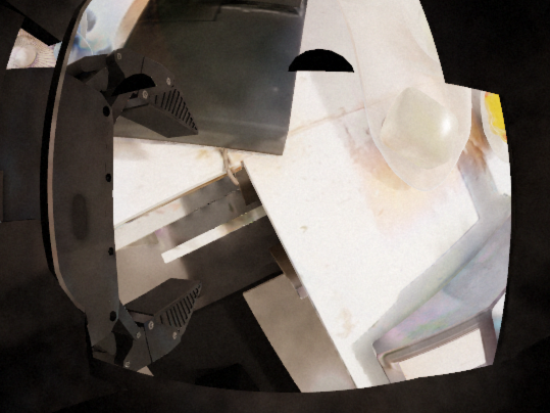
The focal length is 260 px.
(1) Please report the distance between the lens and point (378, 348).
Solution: around 286 mm
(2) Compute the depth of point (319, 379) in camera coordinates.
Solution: around 597 mm
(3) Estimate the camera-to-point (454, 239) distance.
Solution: around 340 mm
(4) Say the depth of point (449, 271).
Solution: around 335 mm
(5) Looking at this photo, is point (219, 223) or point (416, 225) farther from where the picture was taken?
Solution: point (219, 223)
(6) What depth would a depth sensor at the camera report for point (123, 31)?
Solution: around 325 mm
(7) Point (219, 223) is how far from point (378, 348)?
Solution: around 849 mm
